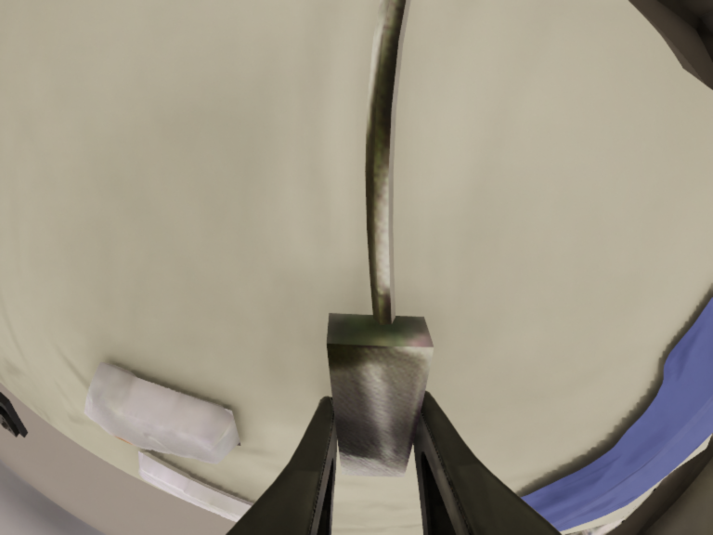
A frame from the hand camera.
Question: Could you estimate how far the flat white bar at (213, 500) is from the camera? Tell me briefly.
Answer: Roughly 18.8 cm from the viewpoint.

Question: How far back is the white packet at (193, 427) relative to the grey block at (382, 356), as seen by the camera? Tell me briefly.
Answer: Around 5.7 cm deeper.

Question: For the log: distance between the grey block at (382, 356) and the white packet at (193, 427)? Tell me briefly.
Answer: That's roughly 11.7 cm.

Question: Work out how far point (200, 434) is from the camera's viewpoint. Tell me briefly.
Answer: Maybe 12.7 cm.

